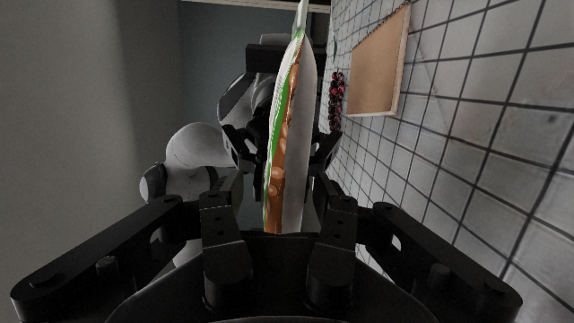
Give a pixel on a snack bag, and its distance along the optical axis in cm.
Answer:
(291,185), 11.9 cm

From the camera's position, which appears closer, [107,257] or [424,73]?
[107,257]

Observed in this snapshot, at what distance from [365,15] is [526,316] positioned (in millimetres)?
511

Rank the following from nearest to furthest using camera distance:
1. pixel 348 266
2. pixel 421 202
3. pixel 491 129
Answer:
pixel 348 266 → pixel 491 129 → pixel 421 202

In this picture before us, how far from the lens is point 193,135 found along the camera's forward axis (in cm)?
54.8

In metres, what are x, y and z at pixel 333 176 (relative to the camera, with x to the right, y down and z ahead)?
(0.132, 0.042, 0.668)

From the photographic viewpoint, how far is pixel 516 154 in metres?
0.175

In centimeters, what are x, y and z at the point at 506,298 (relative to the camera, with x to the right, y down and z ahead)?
(6.0, 3.7, 6.4)

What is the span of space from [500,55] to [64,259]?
0.292m

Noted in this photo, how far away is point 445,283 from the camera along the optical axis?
7.3 centimetres

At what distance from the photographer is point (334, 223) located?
8.5 centimetres

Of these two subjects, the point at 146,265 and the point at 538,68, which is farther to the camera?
the point at 538,68

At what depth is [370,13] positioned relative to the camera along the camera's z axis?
1.472 ft

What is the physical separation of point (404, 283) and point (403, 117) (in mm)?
283

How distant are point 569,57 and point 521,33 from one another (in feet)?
0.139

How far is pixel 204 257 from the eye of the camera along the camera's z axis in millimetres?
62

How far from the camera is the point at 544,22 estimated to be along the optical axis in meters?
0.160

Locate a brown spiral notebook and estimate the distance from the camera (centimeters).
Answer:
[369, 77], 41.8 centimeters

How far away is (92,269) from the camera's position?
0.222 ft
